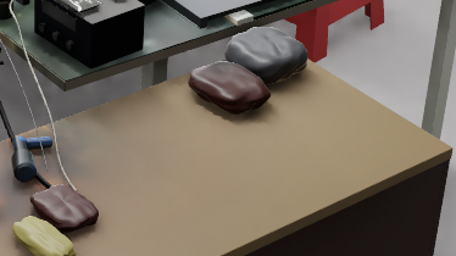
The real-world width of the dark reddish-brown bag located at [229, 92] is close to 0.16 m.
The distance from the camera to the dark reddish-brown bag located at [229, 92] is 2.96 m.
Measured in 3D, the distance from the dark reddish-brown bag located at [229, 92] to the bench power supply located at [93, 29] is 0.30 m.
